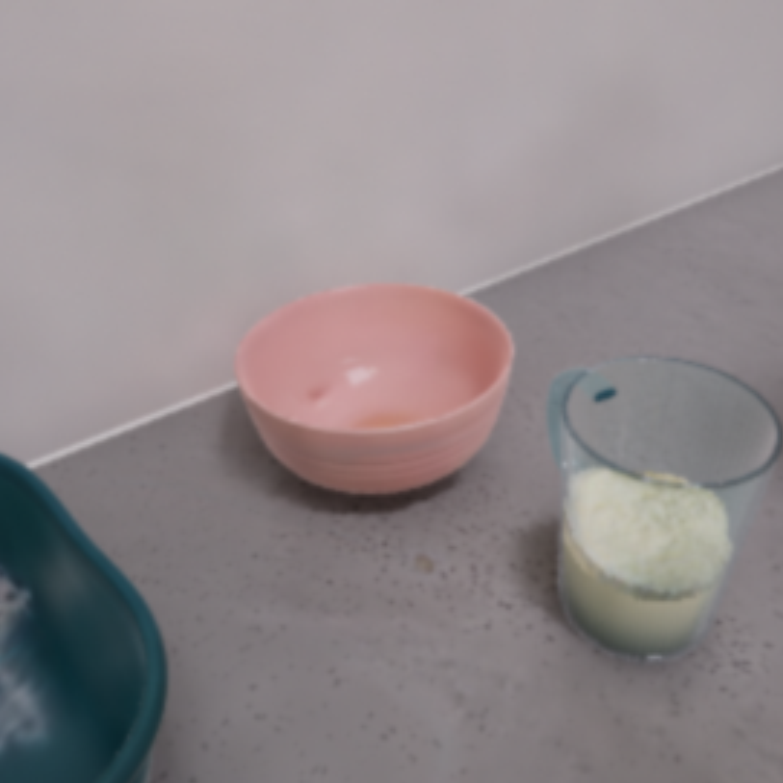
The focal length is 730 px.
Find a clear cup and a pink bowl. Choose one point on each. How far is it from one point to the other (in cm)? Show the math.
Clear cup: pixel (660, 587), depth ≈ 27.9 cm
Pink bowl: pixel (423, 359), depth ≈ 46.5 cm
Offset across the image ≈ 13.2 cm
Depth offset = 46.5 - 27.9 = 18.6 cm
Straight-line distance = √(offset across the image² + depth offset²) = √(13.2² + 18.6²) = 22.8 cm
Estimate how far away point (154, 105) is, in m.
0.382
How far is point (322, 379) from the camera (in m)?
0.454
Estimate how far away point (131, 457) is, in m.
0.425
